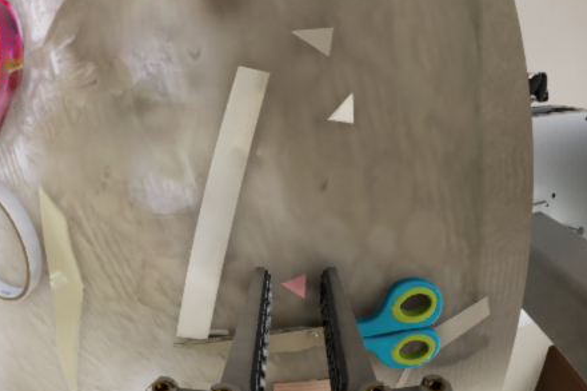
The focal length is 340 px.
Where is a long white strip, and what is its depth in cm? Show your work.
Position in the image: (200, 302)
Endpoints: (202, 199), (236, 207)
Apparent span = sqrt((236 - 202)**2 + (207 - 199)**2) = 35 px
True span ~ 1.6 cm
Depth = focal length * true span / apparent span = 340 * 1.6 / 35 = 15.5 cm
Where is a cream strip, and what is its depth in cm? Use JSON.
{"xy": [68, 328], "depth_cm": 18.1}
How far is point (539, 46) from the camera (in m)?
0.779
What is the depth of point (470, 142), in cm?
14.6
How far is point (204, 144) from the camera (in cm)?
14.7
